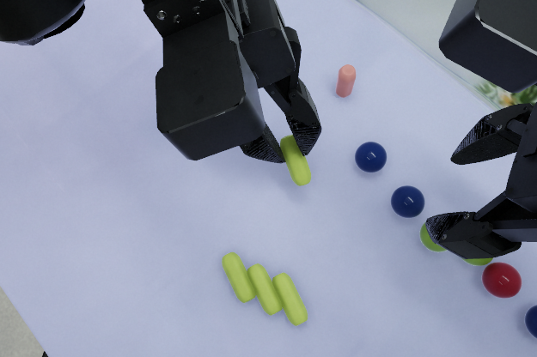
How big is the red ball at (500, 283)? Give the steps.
Actual span ≈ 3.4 cm
Opposite edges: (496, 296), (507, 263)
Apparent span = √((507 − 496)² + (296 − 263)²) = 35 px
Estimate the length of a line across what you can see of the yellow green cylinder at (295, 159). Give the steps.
Actual span ≈ 5.3 cm
Opposite edges: (287, 135), (304, 185)
Apparent span = √((304 − 287)² + (185 − 135)²) = 53 px
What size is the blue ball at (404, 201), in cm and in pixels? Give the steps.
Actual span ≈ 3.4 cm
Opposite edges: (390, 201), (425, 201)
Apparent span = 425 − 390 = 35 px
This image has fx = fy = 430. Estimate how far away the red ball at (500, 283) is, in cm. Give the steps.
Distance from the camera = focal length × actual span ÷ apparent span = 430 × 3.4 ÷ 35 = 41.8 cm
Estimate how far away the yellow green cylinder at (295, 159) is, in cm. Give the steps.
Distance from the camera = focal length × actual span ÷ apparent span = 430 × 5.3 ÷ 53 = 43.0 cm
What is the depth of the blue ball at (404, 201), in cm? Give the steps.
Distance from the camera = focal length × actual span ÷ apparent span = 430 × 3.4 ÷ 35 = 41.8 cm
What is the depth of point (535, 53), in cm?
17.3
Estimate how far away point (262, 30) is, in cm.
28.2
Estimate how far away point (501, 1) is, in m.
0.176
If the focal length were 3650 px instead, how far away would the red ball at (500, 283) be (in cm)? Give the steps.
Distance from the camera = focal length × actual span ÷ apparent span = 3650 × 3.4 ÷ 35 = 354.6 cm
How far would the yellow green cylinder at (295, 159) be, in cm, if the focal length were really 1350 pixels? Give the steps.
Distance from the camera = focal length × actual span ÷ apparent span = 1350 × 5.3 ÷ 53 = 135.0 cm
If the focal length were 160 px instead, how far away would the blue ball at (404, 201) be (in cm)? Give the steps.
Distance from the camera = focal length × actual span ÷ apparent span = 160 × 3.4 ÷ 35 = 15.5 cm
